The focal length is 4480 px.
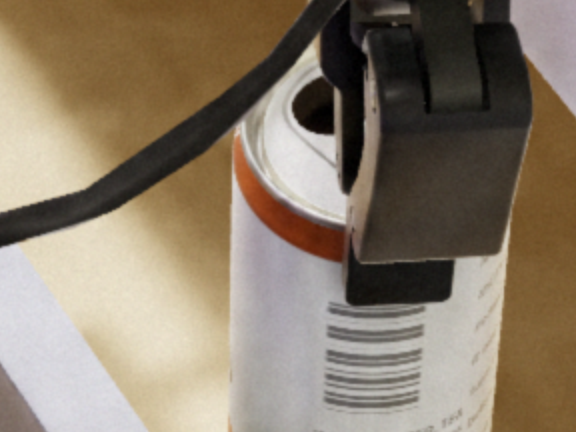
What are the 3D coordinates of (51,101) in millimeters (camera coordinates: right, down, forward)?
(-72, -35, 1354)

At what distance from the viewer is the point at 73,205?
681mm

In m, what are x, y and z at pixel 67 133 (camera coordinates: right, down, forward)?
(-0.066, -0.025, 1.346)

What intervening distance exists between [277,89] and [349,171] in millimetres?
68

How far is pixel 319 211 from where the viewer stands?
882 mm

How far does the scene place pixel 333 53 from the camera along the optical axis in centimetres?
82.8

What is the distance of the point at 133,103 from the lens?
135.5 cm

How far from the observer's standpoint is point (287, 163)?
2.916 feet

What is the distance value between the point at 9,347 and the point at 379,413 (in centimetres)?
9.4

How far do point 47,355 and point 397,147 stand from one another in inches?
7.81

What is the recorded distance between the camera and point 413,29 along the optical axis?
801 mm

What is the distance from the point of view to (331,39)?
826 millimetres

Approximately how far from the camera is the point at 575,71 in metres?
1.002

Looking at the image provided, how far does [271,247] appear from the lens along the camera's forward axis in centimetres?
89.1

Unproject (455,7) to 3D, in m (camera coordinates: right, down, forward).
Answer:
(0.030, -0.037, 0.793)
